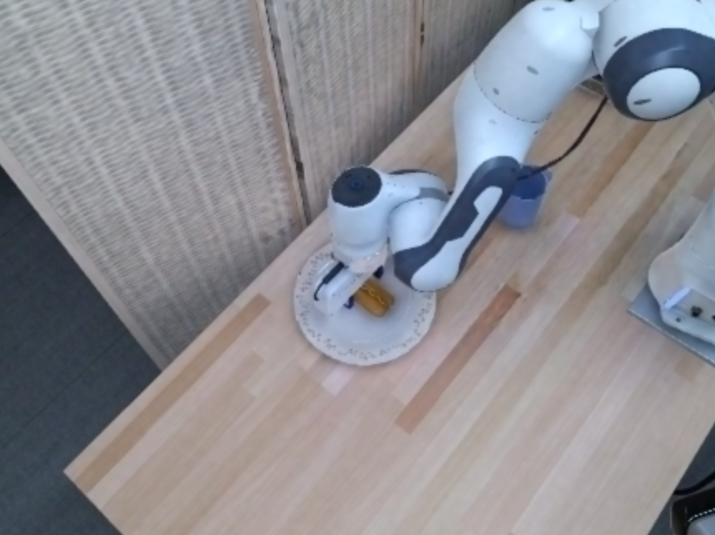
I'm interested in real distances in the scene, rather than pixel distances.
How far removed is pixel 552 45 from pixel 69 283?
187.9 centimetres

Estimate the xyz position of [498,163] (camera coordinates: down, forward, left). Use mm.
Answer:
(-123, 822, -167)

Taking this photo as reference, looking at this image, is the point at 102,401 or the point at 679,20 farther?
the point at 102,401

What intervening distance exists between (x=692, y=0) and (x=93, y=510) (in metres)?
1.807

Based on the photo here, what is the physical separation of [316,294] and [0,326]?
1490 mm

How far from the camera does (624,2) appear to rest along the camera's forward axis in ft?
2.332

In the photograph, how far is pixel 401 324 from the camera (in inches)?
48.02

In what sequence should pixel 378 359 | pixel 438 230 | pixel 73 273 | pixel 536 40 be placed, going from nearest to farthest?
pixel 536 40
pixel 438 230
pixel 378 359
pixel 73 273

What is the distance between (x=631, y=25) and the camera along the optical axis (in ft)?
2.275

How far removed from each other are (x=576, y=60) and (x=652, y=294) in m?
0.617

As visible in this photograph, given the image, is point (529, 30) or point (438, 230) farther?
point (438, 230)

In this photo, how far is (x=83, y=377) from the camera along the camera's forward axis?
6.702 ft

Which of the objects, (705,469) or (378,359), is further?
(705,469)

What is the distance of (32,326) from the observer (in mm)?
2134

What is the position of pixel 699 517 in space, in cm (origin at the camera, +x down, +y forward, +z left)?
(18.0, 50.7, -24.6)

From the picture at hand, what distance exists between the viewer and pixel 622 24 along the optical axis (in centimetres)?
70.2

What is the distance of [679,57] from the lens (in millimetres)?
663

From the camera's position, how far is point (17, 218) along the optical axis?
2.338m

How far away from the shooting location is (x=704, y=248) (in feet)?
3.450

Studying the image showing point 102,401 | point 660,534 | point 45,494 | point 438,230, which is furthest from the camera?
point 102,401

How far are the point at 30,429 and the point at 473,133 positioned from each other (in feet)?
5.539

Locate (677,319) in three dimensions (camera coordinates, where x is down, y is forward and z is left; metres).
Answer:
(0.089, 1.192, -0.545)

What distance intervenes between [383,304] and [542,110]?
0.520 meters
